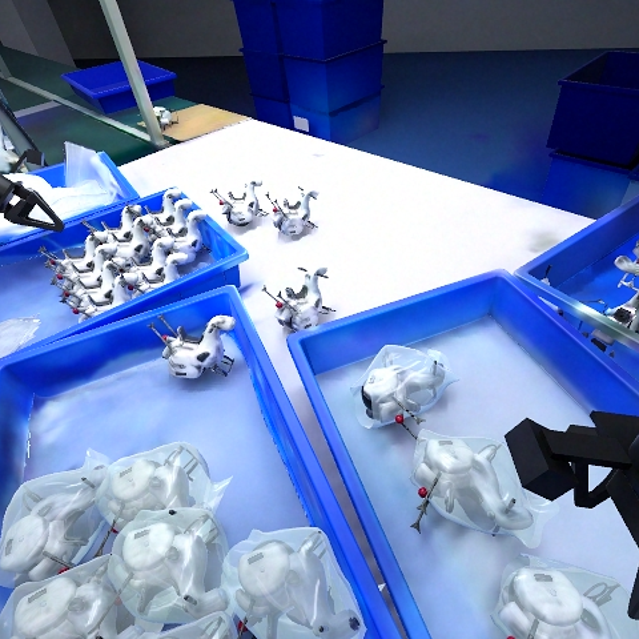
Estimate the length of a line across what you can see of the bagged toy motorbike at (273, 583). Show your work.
Real size ≈ 12.3 cm
Edges: (226, 583), (349, 583)
Apparent size = 349 - 226 = 123 px
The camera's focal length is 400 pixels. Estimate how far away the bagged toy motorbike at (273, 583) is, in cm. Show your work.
Depth = focal length · real size / apparent size = 400 · 12.3 / 123 = 40.0 cm
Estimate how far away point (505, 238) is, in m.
0.867
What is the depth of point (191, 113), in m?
1.648
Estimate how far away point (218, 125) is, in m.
1.512
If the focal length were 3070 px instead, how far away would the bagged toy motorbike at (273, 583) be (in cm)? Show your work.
Depth = focal length · real size / apparent size = 3070 · 12.3 / 123 = 307.0 cm
